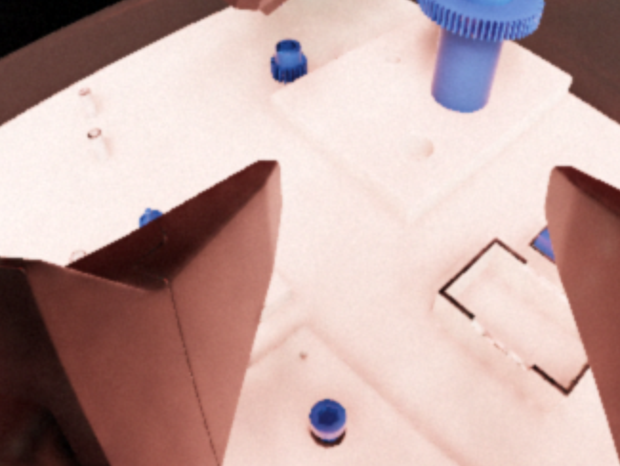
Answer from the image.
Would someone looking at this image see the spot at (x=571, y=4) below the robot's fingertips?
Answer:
no
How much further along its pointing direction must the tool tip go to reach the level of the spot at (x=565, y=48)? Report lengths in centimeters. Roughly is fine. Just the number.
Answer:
29
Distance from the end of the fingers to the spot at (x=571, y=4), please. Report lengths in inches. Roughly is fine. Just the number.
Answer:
15
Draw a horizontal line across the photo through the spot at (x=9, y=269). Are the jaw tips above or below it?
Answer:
above
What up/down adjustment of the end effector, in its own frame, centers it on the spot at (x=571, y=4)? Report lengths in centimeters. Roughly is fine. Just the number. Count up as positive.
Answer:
-2
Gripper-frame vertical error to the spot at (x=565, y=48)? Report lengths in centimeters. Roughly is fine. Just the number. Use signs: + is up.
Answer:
-5
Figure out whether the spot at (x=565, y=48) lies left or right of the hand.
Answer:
right
